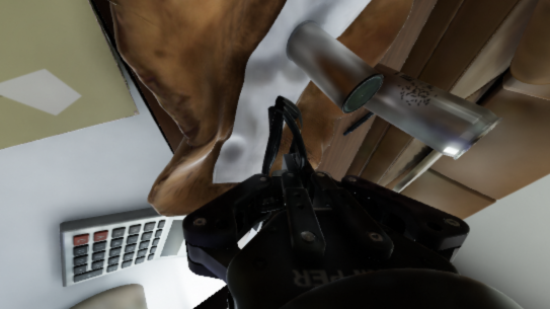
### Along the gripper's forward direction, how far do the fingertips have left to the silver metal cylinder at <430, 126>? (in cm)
about 4.3 centimetres

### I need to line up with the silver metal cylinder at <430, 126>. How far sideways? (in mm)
154 millimetres to the right

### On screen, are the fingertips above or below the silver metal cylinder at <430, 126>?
below

